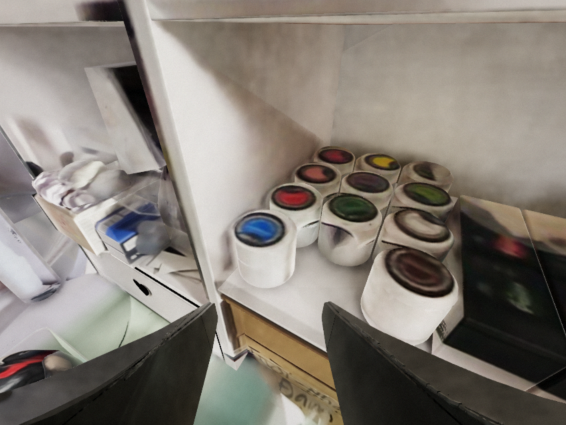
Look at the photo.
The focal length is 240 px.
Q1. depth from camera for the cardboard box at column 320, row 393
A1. I'd say 19.6 centimeters.

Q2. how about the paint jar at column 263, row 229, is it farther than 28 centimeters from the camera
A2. No

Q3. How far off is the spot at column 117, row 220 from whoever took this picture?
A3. The depth is 18.4 centimeters.

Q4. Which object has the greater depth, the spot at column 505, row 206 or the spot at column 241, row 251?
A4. Farther: the spot at column 505, row 206

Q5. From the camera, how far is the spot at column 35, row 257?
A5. Depth: 25.7 centimeters.

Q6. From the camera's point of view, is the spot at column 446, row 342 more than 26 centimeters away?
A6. No

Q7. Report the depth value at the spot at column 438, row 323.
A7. Its depth is about 11.3 centimeters.

